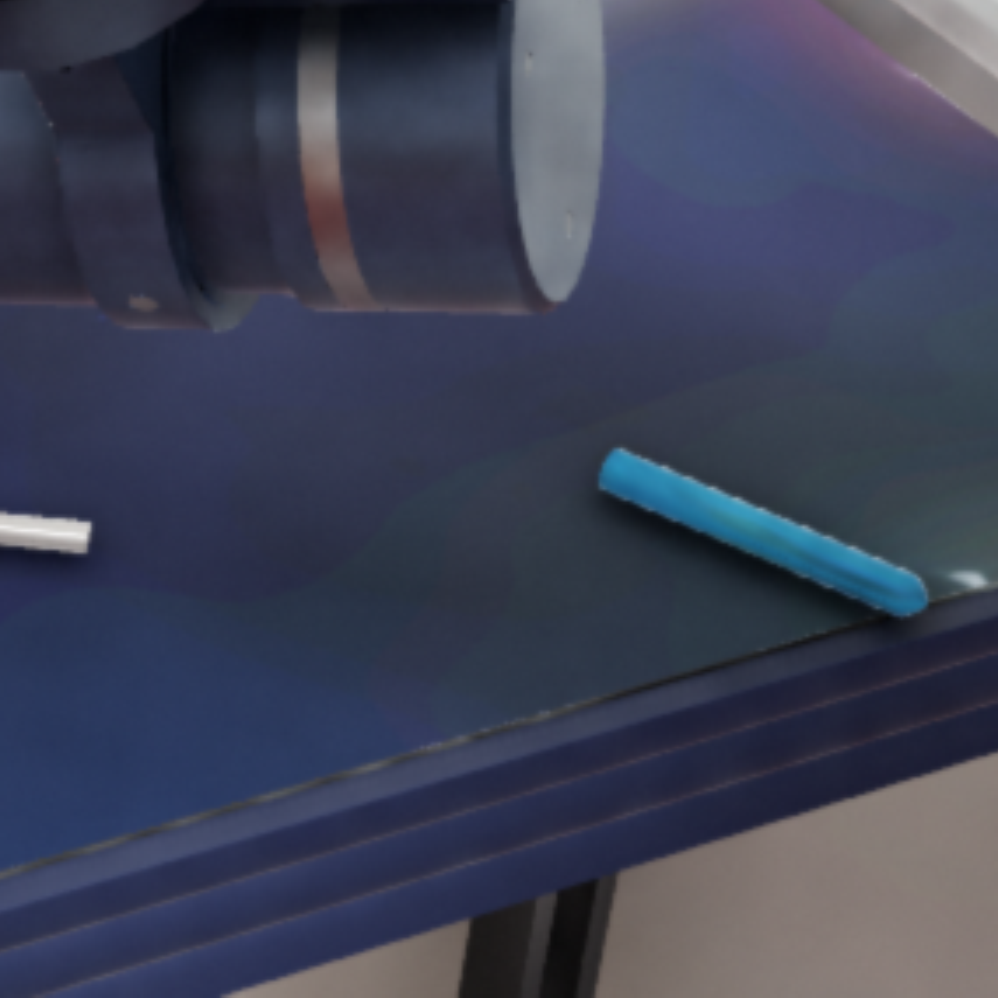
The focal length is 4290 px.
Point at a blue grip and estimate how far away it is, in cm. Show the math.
Position in the image: (814, 555)
Opposite edges: (602, 465), (927, 604)
Size in the image = √((927 − 602)² + (604 − 465)²) = 353 px
True size ≈ 9.6 cm
Depth = focal length × true size ÷ size in the image = 4290 × 9.6 ÷ 353 = 116.7 cm
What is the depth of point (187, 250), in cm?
71.1
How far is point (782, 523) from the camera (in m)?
1.141
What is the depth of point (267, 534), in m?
1.135
